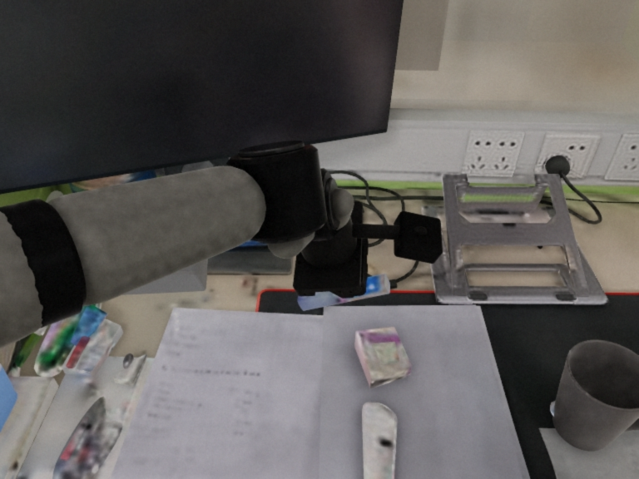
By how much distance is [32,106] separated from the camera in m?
0.607

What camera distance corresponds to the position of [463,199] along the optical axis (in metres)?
0.836

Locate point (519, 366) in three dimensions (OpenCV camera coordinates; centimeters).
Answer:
(24.6, 15.6, 65.1)

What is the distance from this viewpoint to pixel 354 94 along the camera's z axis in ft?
2.377

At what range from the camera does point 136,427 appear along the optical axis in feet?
1.948

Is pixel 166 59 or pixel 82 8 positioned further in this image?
pixel 166 59

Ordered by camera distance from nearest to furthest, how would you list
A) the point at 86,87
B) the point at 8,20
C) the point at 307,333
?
the point at 8,20 → the point at 86,87 → the point at 307,333

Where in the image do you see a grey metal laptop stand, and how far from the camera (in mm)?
(482, 209), 866 mm

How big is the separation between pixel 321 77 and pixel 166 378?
0.426m

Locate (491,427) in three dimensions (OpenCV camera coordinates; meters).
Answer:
(0.191, 0.209, 0.588)

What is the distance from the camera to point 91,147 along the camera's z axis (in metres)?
0.662

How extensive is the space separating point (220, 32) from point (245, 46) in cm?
3.5

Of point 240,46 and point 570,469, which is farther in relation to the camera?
point 240,46

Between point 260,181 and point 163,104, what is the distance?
36.9 centimetres

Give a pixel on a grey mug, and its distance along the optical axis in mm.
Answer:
(606, 387), 582 mm

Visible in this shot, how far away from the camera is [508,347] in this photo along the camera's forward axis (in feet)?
2.204

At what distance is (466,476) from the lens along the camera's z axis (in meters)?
0.549

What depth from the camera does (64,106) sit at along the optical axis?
0.617 metres

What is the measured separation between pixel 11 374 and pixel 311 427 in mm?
361
